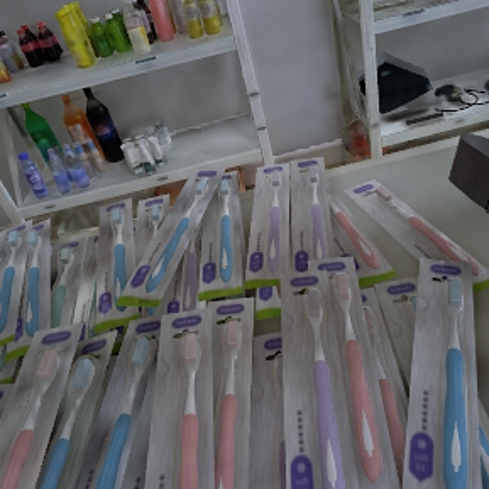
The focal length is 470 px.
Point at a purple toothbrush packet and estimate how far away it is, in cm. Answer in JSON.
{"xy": [308, 329], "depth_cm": 38.9}
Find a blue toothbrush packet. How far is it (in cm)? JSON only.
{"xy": [449, 315], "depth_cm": 37.8}
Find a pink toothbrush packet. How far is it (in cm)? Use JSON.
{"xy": [378, 469], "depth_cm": 29.3}
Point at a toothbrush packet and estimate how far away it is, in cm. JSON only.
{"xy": [153, 278], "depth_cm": 47.2}
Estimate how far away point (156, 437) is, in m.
0.332
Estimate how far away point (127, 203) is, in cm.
64.3
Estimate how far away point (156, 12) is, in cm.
190.3
